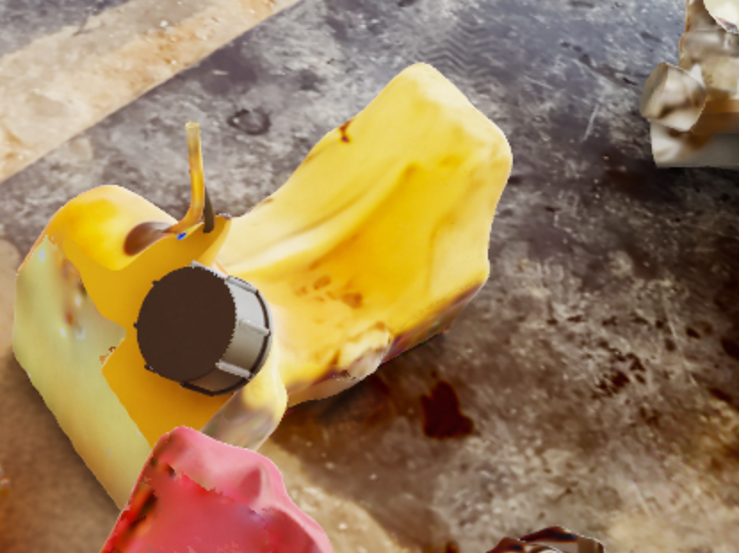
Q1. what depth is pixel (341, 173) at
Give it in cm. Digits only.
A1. 76.2

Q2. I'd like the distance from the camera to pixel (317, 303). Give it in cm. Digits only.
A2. 73.4

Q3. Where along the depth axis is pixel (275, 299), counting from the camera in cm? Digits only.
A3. 72.6

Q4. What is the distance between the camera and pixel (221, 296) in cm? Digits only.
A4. 59.8

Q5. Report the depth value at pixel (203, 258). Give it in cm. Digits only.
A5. 64.0

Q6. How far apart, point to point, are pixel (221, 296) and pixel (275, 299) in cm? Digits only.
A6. 12.8

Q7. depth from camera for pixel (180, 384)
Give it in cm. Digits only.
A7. 59.8

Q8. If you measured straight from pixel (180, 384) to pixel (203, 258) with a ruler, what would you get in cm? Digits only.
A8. 6.3

